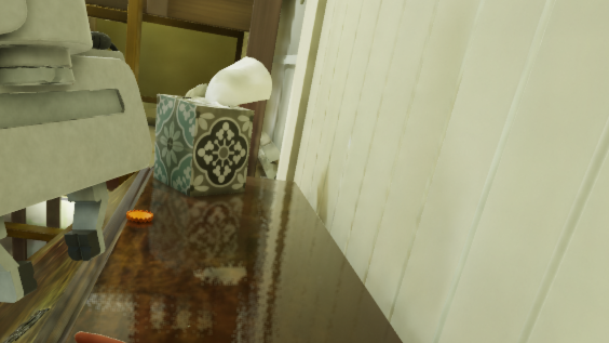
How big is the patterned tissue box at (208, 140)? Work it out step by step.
True size ≈ 14.8 cm
Endpoints: (155, 138), (250, 142)
Apparent size = √((250 - 155)² + (142 - 138)²) = 95 px
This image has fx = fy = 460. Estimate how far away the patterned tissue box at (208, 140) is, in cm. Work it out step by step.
Distance from the camera = focal length × true size / apparent size = 460 × 14.8 / 95 = 71.7 cm
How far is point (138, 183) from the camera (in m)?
0.72
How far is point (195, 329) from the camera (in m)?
0.36
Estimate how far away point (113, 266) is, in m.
0.44
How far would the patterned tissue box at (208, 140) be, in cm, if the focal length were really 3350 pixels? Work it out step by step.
Distance from the camera = focal length × true size / apparent size = 3350 × 14.8 / 95 = 521.9 cm
